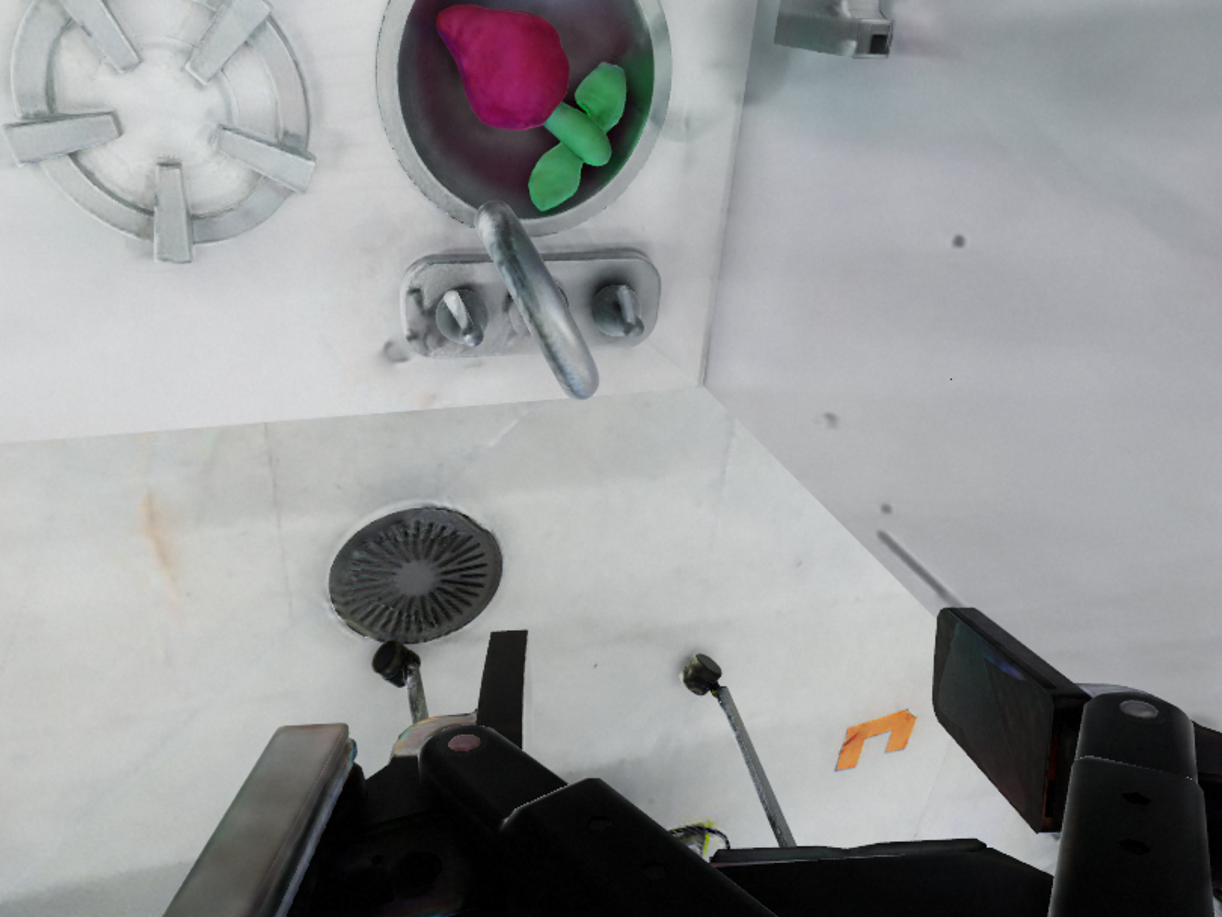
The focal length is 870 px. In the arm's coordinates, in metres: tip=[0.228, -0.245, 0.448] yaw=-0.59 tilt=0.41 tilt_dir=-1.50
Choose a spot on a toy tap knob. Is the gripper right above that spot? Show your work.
Toy tap knob: at (459, 323)
Going straight down, the gripper lands at: (421, 198)
Offset right in the image ~ 0.005 m
Offset up in the image ~ -0.054 m
Image right, in the arm's axes = (cos(yaw), sin(yaw)) = (cos(-0.59), sin(-0.59)) = (0.831, -0.556)
Image up, in the arm's axes = (-sin(yaw), cos(yaw)) = (0.556, 0.831)
Move = offset right * image right + offset up * image up = 0.005 * (0.831, -0.556) + (-0.054) * (0.556, 0.831) = (-0.026, -0.048) m
New position = tip + move = (0.228, -0.245) + (-0.026, -0.048) = (0.202, -0.293) m
Length of the move = sqrt((-0.026)**2 + (-0.048)**2) = 0.055 m
Lined up (within 0.02 m)? 0.055 >= 0.02, so no
